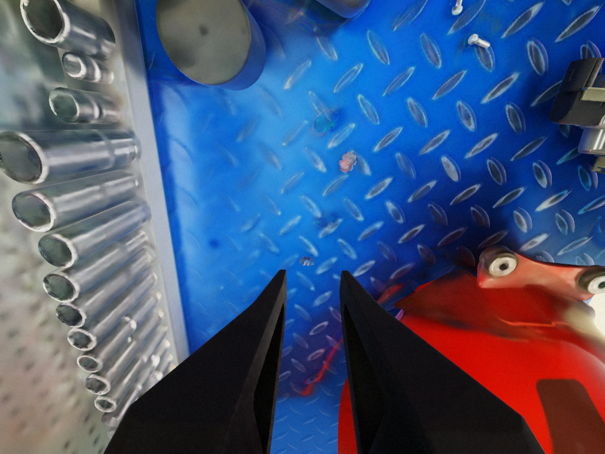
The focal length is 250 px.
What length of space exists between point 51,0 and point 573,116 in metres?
0.342

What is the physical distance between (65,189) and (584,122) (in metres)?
0.353

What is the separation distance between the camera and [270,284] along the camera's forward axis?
9.6cm

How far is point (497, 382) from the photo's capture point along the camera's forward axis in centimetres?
16.5

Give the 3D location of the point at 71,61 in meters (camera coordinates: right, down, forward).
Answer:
(-0.148, -0.106, 0.159)

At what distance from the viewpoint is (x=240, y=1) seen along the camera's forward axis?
14.7cm

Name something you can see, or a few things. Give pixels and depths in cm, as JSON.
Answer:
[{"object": "socket", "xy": [59, 151], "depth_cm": 13.7}, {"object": "short wide cylinder", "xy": [231, 38], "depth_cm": 15.4}]

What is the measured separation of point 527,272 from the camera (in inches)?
7.84

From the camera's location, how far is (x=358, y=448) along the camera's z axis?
83 mm

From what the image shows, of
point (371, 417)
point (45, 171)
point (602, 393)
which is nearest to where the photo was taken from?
point (371, 417)

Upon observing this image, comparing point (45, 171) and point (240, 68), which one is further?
point (240, 68)

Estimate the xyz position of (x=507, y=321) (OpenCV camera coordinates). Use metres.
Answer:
(0.150, 0.069, 0.181)

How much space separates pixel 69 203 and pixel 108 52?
0.108 m

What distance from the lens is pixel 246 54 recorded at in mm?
157

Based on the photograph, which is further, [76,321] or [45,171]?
[76,321]

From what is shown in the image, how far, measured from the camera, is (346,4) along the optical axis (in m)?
0.157

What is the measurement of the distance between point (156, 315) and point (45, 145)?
0.586 feet

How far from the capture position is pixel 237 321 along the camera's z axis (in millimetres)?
70
